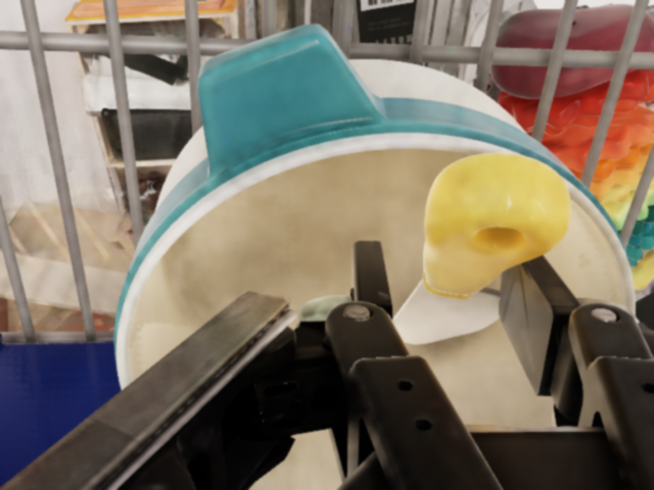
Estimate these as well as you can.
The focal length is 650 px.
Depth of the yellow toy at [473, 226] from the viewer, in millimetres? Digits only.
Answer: 120
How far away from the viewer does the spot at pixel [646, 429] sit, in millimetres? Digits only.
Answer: 86
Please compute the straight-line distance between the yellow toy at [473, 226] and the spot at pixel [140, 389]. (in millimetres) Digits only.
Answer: 64
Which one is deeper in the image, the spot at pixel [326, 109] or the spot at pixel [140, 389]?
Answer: spot at pixel [326, 109]
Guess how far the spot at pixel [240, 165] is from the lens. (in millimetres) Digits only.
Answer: 128
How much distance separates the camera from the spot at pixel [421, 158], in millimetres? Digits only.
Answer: 191
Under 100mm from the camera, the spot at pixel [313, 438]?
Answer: Nope.
